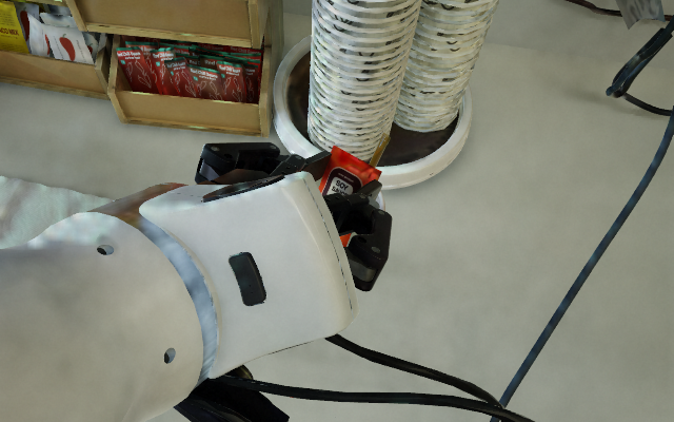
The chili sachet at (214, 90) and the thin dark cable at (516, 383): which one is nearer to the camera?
The thin dark cable.
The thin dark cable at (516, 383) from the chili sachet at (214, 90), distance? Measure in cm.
40.3 centimeters.
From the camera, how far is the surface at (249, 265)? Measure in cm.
20.1 centimeters.
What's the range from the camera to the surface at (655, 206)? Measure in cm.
59.2 centimeters.
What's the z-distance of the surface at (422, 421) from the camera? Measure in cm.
46.5 centimeters.
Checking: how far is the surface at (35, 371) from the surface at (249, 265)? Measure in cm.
7.8 centimeters.
